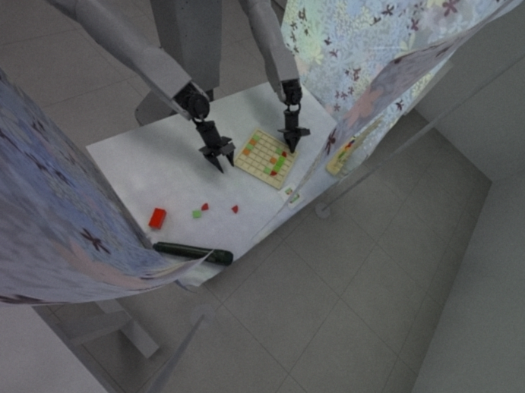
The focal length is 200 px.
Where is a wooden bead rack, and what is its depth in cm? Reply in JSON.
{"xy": [333, 169], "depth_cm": 93.1}
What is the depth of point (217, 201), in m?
0.75
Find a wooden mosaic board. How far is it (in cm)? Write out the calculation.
Pixel: (256, 158)
Opposite edges: (244, 145), (289, 170)
Span in pixels = √((289 − 244)² + (170 − 145)²) = 51 px
Actual span ≈ 21.6 cm
Distance = focal length × actual span ÷ span in pixels = 200 × 21.6 ÷ 51 = 84.7 cm
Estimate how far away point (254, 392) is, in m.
1.20
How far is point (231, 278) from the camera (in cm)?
136.8
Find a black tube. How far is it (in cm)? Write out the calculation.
Pixel: (178, 249)
Opposite edges: (152, 247), (216, 256)
Span in pixels = √((216 − 152)² + (256 − 247)²) = 65 px
Actual span ≈ 19.2 cm
Distance = focal length × actual span ÷ span in pixels = 200 × 19.2 ÷ 65 = 59.1 cm
